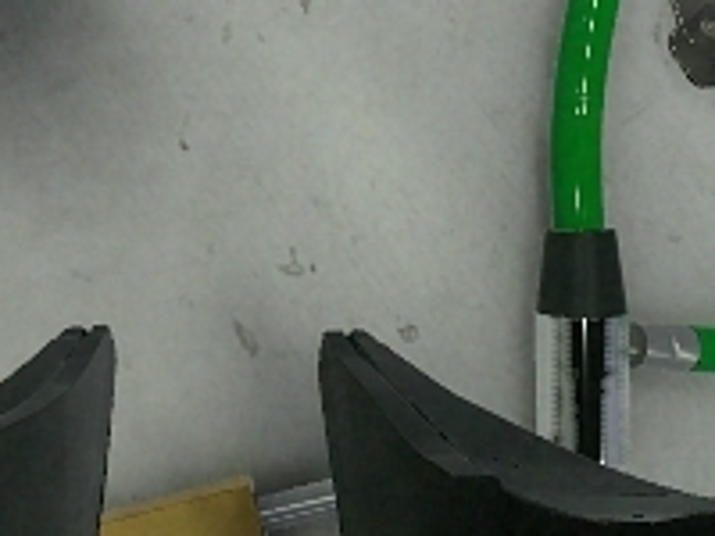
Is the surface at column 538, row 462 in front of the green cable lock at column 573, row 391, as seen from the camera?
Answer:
Yep.
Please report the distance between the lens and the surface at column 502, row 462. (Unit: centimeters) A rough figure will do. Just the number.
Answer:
9
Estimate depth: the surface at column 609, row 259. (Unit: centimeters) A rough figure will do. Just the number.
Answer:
22
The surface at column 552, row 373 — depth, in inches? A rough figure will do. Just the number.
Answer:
9
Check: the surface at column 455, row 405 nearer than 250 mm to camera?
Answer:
Yep.
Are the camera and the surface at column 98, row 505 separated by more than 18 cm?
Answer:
Nope.
